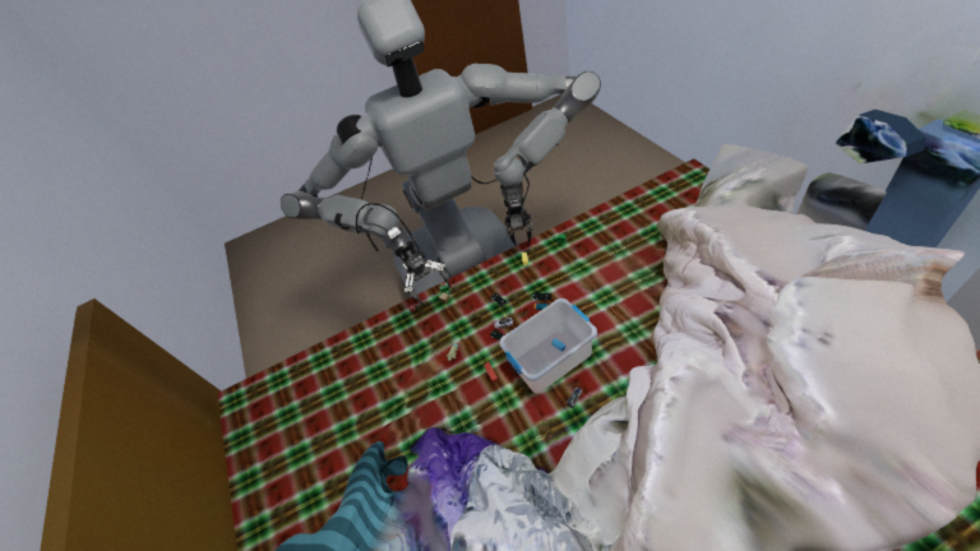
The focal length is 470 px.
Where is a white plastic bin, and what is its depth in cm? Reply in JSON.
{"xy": [562, 315], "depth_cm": 151.0}
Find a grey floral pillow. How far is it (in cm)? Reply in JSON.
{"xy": [498, 498], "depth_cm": 105.2}
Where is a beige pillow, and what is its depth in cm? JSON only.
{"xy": [585, 449], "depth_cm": 105.2}
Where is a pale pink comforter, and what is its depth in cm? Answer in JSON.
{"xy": [784, 420], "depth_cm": 91.0}
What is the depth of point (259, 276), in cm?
278.4
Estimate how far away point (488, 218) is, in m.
2.35
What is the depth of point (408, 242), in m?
1.43
